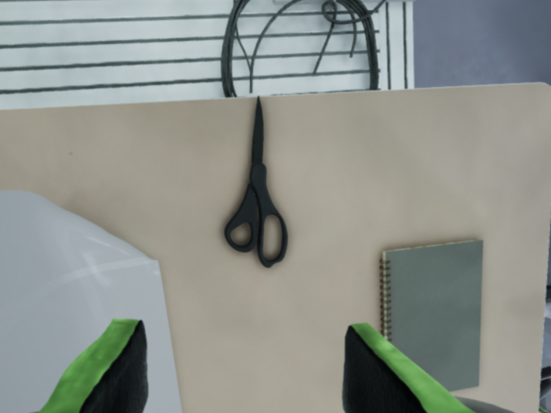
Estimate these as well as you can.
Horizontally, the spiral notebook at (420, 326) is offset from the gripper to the right.
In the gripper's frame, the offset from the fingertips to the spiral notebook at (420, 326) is 239 millimeters right, 104 millimeters down and 301 millimeters forward.
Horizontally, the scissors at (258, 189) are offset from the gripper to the right.
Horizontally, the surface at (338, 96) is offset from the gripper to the right.
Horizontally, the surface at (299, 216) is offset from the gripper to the right.
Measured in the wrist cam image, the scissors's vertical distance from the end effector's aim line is 70 millimeters up.
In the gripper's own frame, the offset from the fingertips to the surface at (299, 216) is 74 millimeters right, 40 millimeters up and 279 millimeters forward.
